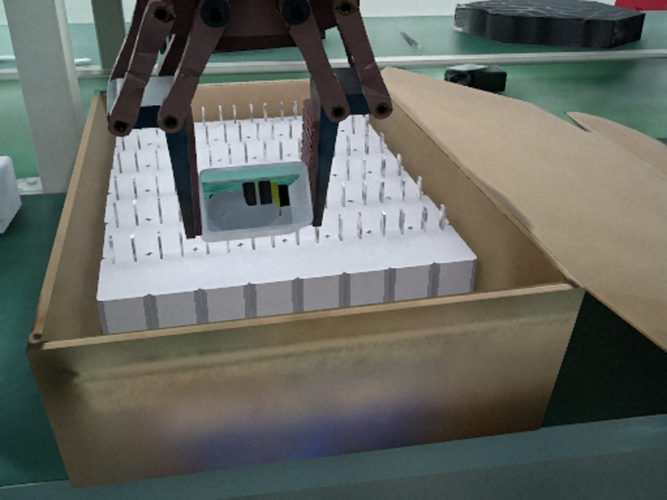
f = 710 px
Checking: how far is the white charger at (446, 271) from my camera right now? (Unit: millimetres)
437 mm
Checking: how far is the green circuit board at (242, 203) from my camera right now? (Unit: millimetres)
310 mm
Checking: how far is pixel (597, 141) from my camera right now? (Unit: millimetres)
718 mm
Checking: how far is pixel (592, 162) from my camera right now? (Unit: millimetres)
621 mm
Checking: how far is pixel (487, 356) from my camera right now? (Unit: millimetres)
350 mm
